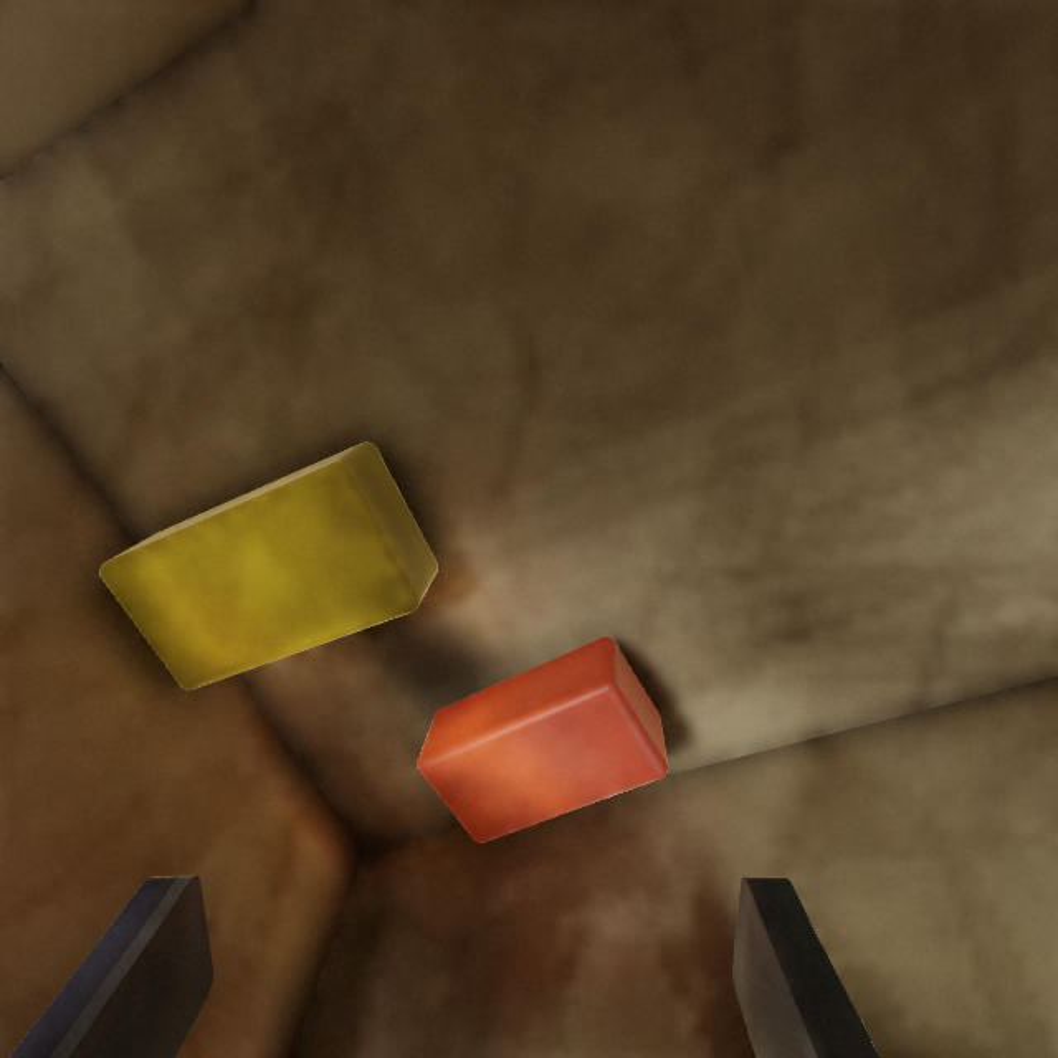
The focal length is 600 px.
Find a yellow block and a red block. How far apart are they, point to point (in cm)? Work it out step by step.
Yellow block: pixel (276, 595), depth: about 13.1 cm
Red block: pixel (582, 736), depth: about 13.6 cm
Gap in the image plane: about 7.4 cm
Depth gap = 13.6 - 13.1 = 0.5 cm
Total distance = sqrt(gap in the image plane^2 + depth gap^2) = sqrt(7.4^2 + 0.5^2) = 7.4 cm
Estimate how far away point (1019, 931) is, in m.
0.10
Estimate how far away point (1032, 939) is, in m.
0.10
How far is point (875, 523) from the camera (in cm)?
13.4
